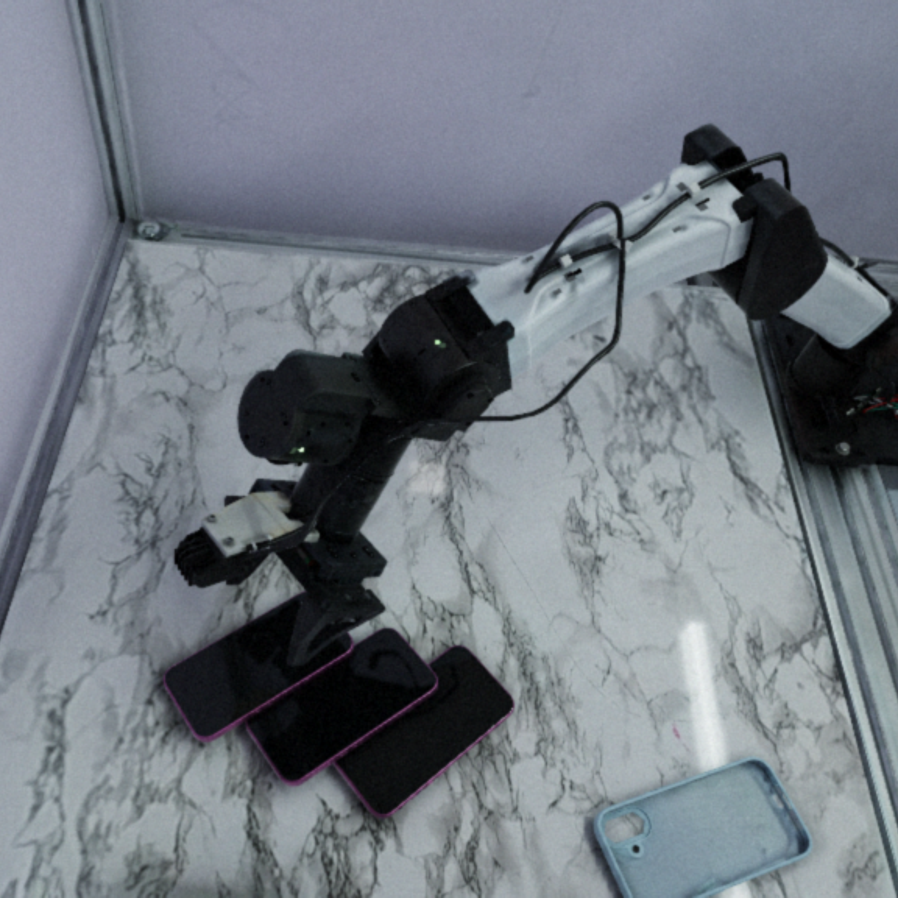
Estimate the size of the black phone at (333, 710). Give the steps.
True span: about 14.7 cm
Endpoints: (265, 757), (417, 654)
Span in pixels = sqrt((417 - 265)^2 + (757 - 654)^2) = 184 px
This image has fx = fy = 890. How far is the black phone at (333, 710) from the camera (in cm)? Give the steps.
Depth = focal length * true span / span in pixels = 890 * 14.7 / 184 = 71.1 cm
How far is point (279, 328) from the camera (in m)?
0.950
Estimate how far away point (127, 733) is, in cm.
69.2
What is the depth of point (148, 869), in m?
0.637
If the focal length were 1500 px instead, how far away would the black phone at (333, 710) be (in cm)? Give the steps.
Depth = focal length * true span / span in pixels = 1500 * 14.7 / 184 = 119.8 cm
